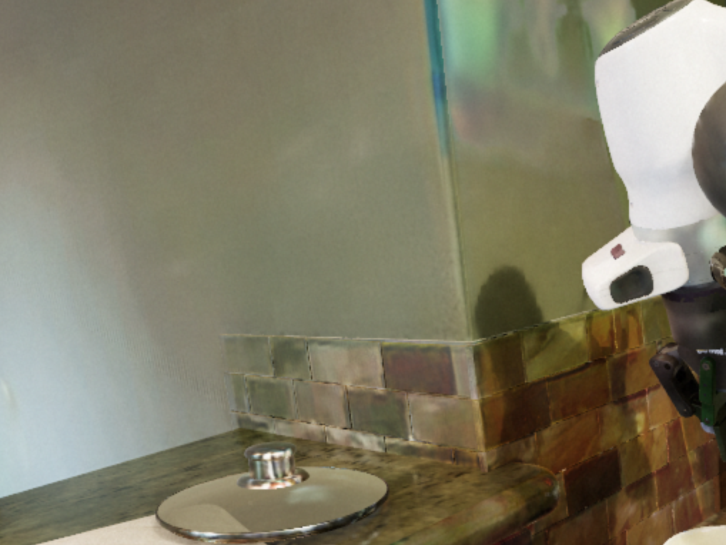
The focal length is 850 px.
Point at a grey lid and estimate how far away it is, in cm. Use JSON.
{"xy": [251, 505], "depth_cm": 65.9}
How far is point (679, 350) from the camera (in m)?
0.677
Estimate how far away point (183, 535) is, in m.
0.653
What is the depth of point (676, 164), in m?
0.555
